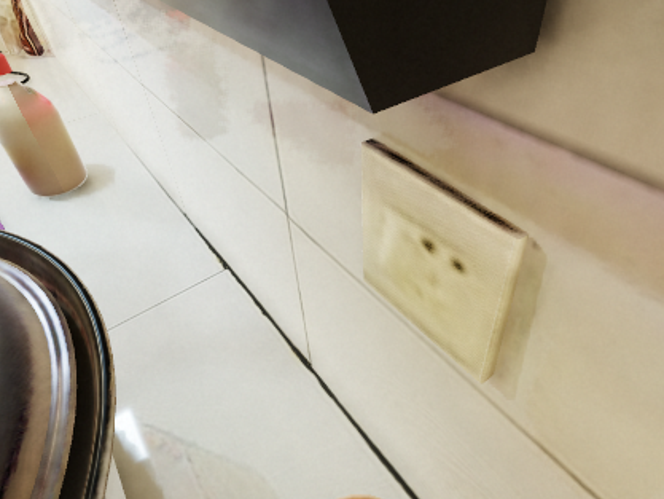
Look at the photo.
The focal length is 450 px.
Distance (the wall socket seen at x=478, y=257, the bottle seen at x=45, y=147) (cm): 70.6
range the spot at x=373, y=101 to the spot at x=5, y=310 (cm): 20.7
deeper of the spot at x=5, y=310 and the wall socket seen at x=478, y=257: spot at x=5, y=310
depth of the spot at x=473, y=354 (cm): 20.5
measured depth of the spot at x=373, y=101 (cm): 9.2
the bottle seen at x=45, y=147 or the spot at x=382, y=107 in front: spot at x=382, y=107
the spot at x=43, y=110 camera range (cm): 64.5
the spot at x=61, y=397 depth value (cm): 18.7
